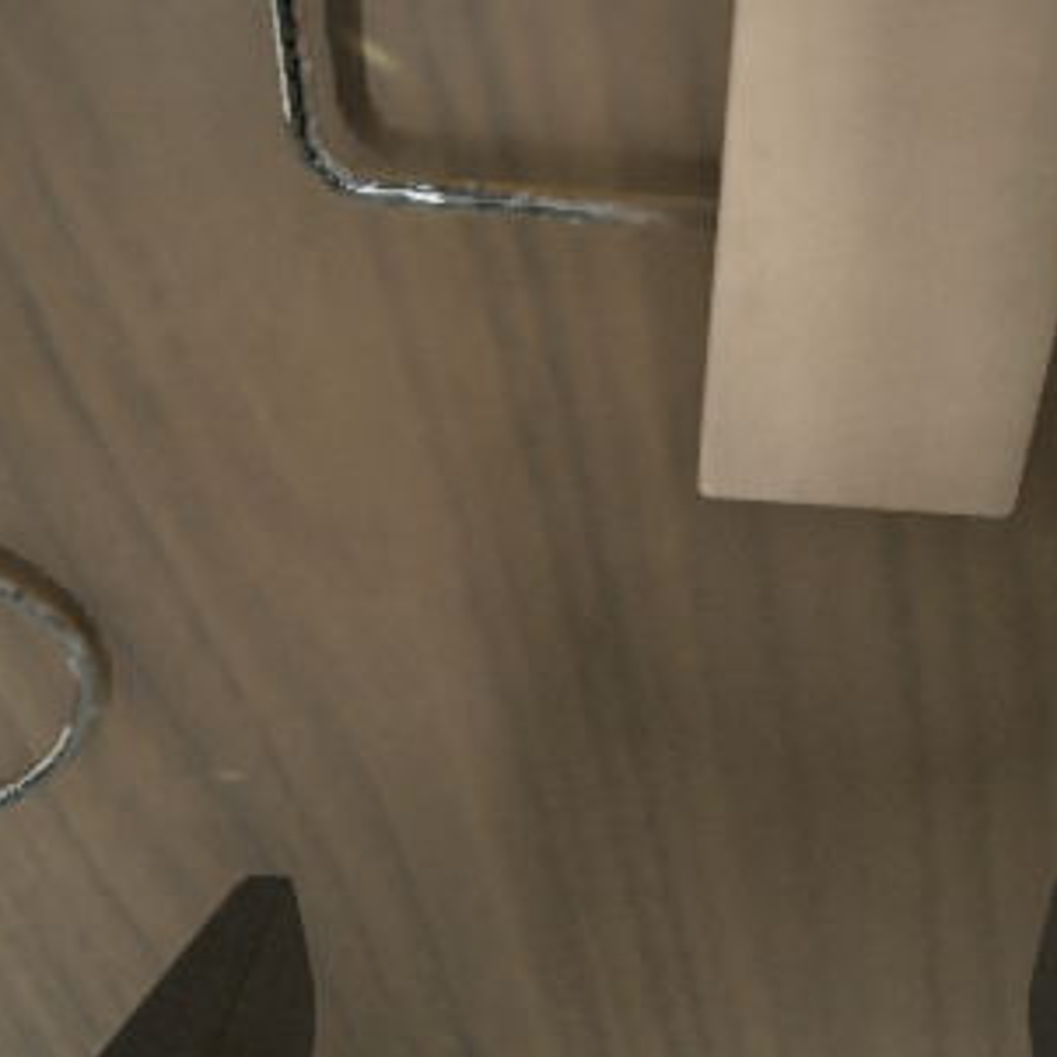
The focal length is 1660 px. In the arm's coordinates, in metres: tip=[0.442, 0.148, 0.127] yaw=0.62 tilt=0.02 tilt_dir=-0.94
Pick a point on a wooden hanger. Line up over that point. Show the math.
Wooden hanger: pixel (61, 628)
Where the gripper would land: (662, 361)
Error right in the image: about -0.064 m
Error up in the image: about -0.031 m
Image right, in the arm's axes = (cos(yaw), sin(yaw)) = (cos(0.62), sin(0.62)) = (0.814, 0.581)
Image up, in the arm's axes = (-sin(yaw), cos(yaw)) = (-0.581, 0.814)
Move = error right * image right + error up * image up = -0.064 * (0.814, 0.581) + (-0.031) * (-0.581, 0.814) = (-0.034, -0.062) m
Target = tip + move = (0.442, 0.148) + (-0.034, -0.062) = (0.408, 0.086) m
Distance to move = sqrt((-0.034)^2 + (-0.062)^2) = 0.071 m
Lined up before the move (within 0.02 m)? 0.071 >= 0.02, so no
